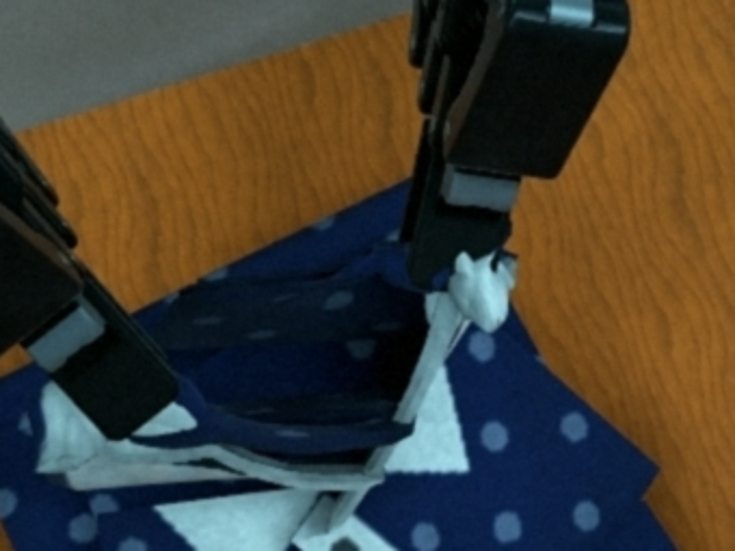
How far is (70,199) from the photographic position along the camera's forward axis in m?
0.660

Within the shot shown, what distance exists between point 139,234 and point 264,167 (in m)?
0.044

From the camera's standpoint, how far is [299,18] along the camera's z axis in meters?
0.756

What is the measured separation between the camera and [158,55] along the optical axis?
2.476ft

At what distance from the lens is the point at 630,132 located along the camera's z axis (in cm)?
66.2

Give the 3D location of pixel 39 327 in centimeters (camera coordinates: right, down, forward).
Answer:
(-7.4, 1.2, 48.0)

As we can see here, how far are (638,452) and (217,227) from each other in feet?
0.481

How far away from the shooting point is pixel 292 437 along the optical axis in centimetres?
52.3

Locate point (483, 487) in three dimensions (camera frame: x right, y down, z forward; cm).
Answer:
(3.2, 5.9, 59.1)

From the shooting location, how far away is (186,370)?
632 mm

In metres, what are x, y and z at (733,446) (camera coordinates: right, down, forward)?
(0.108, 0.050, 0.628)

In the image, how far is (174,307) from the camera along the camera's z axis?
0.547m

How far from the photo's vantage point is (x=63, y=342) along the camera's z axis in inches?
19.00

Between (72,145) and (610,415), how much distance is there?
0.613 feet

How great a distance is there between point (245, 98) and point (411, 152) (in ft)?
0.182

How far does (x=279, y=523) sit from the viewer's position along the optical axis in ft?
1.914
